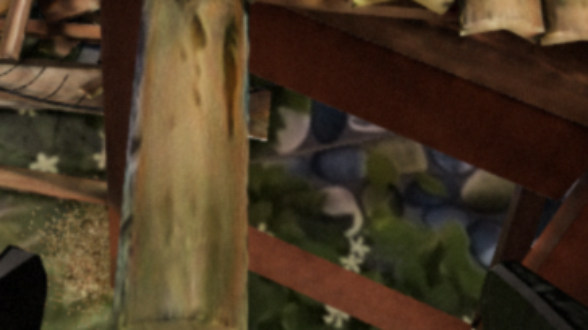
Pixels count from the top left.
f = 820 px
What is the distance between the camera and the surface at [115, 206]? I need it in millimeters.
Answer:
about 470 mm
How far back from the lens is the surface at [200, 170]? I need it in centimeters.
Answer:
about 21 cm
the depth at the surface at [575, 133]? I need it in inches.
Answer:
about 11 in
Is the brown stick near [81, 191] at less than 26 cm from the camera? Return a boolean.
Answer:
false
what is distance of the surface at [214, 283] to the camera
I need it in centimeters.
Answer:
about 20 cm
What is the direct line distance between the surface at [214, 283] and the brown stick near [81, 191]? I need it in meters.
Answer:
about 0.44 m
